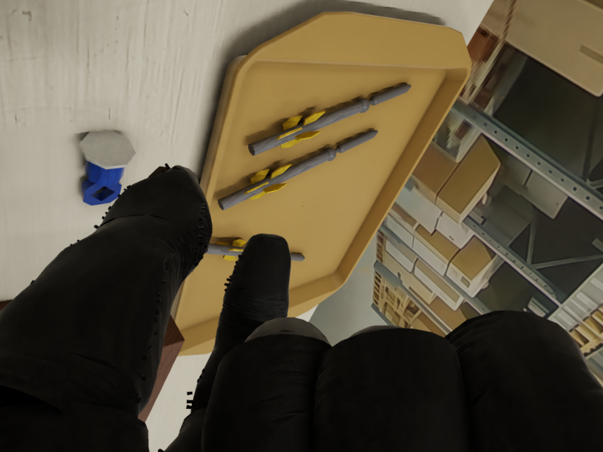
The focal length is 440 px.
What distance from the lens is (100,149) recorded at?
0.282 m

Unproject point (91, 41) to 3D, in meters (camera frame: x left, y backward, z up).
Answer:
(0.118, -0.250, 0.104)

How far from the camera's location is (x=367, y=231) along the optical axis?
24.27 inches

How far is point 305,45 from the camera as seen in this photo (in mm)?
307

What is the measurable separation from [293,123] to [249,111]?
0.153 feet

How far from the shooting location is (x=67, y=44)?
0.244 m

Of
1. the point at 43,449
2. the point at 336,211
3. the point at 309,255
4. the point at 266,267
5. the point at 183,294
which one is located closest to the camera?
the point at 43,449

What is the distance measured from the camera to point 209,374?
0.393 feet

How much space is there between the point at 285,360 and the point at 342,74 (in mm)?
359

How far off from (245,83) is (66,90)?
120 mm

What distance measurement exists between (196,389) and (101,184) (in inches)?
8.44

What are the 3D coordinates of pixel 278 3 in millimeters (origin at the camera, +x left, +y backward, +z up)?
(16, -304, 153)

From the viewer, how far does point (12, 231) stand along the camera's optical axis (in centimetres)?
30.6

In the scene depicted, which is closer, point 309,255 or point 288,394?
point 288,394

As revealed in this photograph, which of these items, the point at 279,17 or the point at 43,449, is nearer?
the point at 43,449

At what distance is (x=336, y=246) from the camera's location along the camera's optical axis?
0.623 m

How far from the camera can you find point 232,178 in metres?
0.394
